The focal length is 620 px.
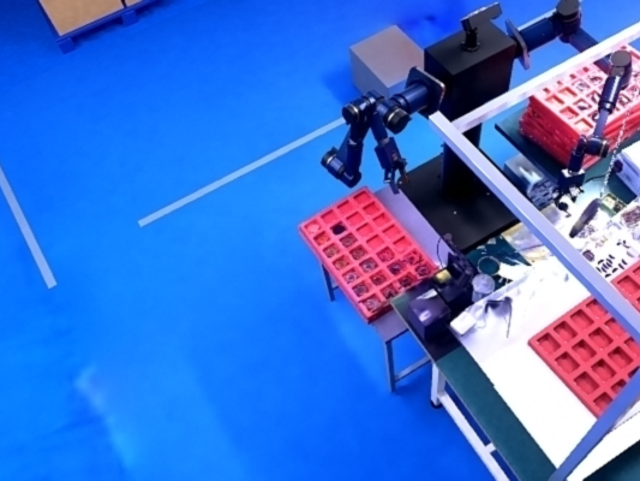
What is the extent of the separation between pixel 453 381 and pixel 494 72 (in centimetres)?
116.2

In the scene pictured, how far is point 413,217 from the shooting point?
2655 mm

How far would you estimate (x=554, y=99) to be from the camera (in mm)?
2626

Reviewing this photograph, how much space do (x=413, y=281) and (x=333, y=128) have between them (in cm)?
166.8

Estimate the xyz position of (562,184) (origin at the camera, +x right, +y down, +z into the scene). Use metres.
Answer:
(0.912, -0.210, 2.295)

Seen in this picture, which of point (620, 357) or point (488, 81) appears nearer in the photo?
point (620, 357)

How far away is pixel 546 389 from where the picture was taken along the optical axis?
78.19 inches

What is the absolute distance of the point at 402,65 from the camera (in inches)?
142.91

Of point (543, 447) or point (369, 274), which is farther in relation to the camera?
point (369, 274)

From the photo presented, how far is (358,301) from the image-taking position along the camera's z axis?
2408 mm

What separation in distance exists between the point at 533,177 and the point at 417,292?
112.9 centimetres

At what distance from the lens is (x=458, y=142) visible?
52.35 inches

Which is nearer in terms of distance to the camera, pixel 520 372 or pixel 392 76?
pixel 520 372

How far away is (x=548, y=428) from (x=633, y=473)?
0.290 meters

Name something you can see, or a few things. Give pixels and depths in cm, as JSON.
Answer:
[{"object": "black box", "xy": [453, 291], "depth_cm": 218.0}, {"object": "red tray", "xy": [366, 215], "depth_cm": 262.1}]

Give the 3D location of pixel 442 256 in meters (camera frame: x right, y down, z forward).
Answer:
(0.506, 0.067, 2.531)

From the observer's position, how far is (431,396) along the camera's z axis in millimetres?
2773

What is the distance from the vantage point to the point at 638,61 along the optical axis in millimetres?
2655
